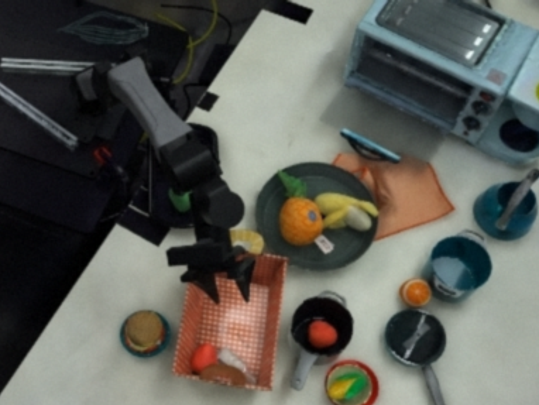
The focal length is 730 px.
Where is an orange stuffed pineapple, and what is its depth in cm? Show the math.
Location: (302, 229)
Edges: (279, 221), (315, 205)
Size in the image = sqrt((315 - 279)^2 + (221 - 205)^2) = 39 px
True size ≈ 7.8 cm
Depth = focal length * true size / size in the image = 730 * 7.8 / 39 = 146.0 cm
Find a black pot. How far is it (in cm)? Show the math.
Location: (311, 356)
Edges: (293, 313), (334, 361)
Size in the image = sqrt((334 - 293)^2 + (361 - 313)^2) = 63 px
True size ≈ 11.6 cm
Depth = focal length * true size / size in the image = 730 * 11.6 / 63 = 134.4 cm
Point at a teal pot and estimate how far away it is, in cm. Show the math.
Location: (460, 256)
Edges: (436, 244), (479, 287)
Size in the image = sqrt((479 - 436)^2 + (287 - 244)^2) = 61 px
True size ≈ 12.2 cm
Depth = focal length * true size / size in the image = 730 * 12.2 / 61 = 146.0 cm
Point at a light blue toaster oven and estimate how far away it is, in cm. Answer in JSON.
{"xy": [500, 112], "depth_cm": 157.6}
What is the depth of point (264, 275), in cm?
145.2
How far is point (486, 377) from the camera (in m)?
1.391
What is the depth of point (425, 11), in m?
1.504
